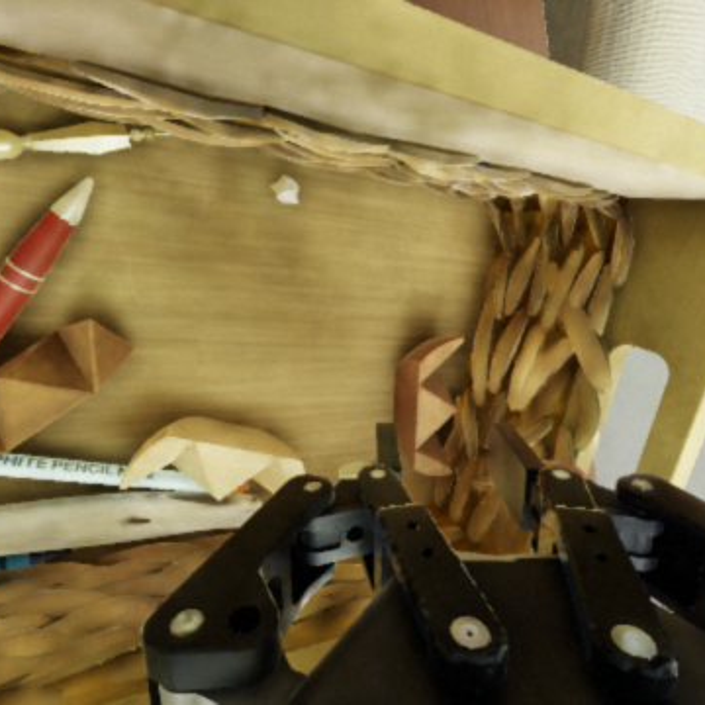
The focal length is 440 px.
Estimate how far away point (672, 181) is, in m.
0.115
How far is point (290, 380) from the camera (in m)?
0.198
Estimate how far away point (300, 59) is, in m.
0.066
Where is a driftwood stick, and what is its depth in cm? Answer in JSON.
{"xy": [149, 521], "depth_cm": 17.8}
